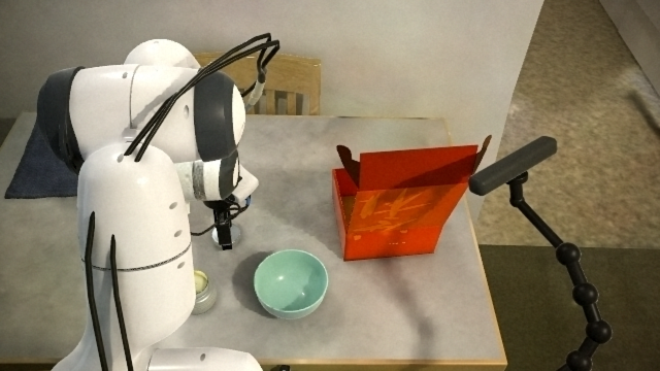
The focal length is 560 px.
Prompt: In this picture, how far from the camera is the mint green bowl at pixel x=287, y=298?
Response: 117.0 centimeters, roughly.

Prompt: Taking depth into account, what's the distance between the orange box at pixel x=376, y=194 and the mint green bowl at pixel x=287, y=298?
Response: My estimate is 32.4 centimeters.

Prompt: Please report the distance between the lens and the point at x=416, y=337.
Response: I'd estimate 112.2 centimeters.

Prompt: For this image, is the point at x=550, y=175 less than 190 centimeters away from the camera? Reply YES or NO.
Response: NO.

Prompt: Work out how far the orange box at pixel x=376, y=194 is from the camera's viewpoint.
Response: Roughly 101.2 centimeters.

